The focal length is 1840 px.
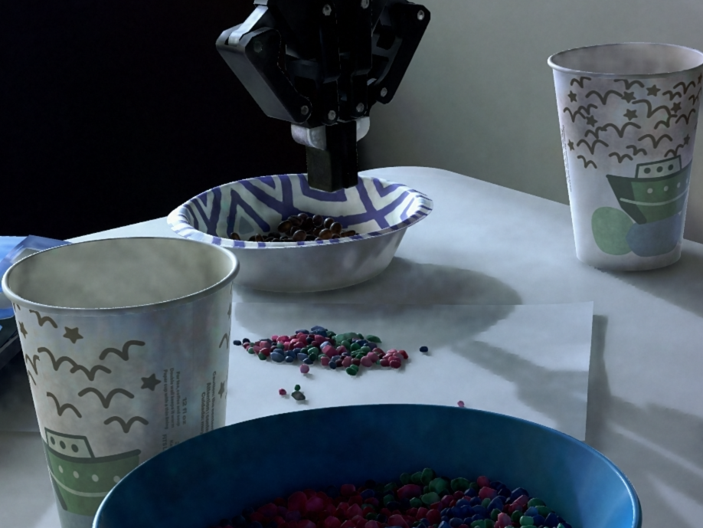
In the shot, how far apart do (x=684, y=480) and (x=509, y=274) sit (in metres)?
0.28

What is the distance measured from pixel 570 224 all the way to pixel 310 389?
11.81 inches

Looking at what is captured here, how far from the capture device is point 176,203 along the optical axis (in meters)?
1.81

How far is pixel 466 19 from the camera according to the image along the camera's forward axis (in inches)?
68.18

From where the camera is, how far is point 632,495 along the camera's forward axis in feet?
1.94

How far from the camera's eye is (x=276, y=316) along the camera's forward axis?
0.97 meters

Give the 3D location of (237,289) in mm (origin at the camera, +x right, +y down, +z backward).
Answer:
(-64, 14, -1021)

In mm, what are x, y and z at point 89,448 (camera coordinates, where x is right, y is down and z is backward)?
(-96, 67, -670)

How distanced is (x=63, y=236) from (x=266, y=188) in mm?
673

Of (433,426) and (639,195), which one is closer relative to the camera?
(433,426)

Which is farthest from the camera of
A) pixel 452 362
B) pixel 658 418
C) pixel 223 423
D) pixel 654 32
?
pixel 654 32

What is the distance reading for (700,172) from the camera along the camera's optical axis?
1.51m

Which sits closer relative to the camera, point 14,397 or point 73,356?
point 73,356

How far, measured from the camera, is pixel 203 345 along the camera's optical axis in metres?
0.67

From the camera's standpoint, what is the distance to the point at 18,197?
1.71m

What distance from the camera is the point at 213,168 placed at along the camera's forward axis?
6.005ft

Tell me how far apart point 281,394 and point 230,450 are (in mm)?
203
